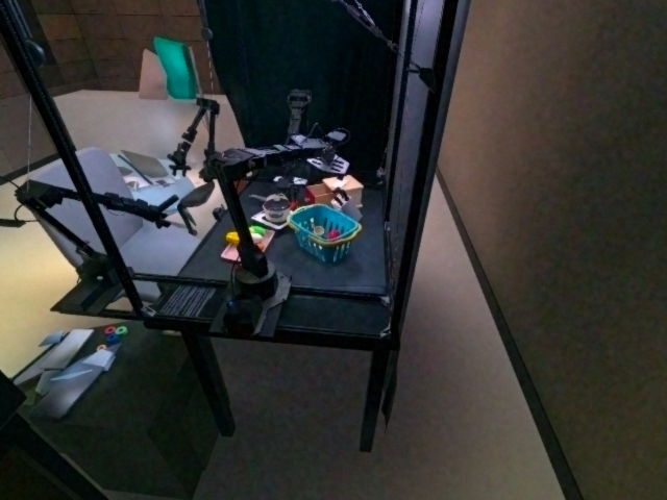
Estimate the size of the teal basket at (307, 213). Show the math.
True size ~ 26.1 cm
Edge pixels: (292, 213), (350, 247)
Size in pixels = sqrt((350 - 292)**2 + (247 - 213)**2) = 67 px
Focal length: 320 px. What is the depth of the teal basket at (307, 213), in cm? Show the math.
Depth = focal length * true size / size in pixels = 320 * 26.1 / 67 = 124.7 cm
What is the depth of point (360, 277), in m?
1.158
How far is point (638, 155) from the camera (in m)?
1.051
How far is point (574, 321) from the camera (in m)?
1.296
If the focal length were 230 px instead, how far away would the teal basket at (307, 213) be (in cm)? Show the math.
Depth = focal length * true size / size in pixels = 230 * 26.1 / 67 = 89.6 cm
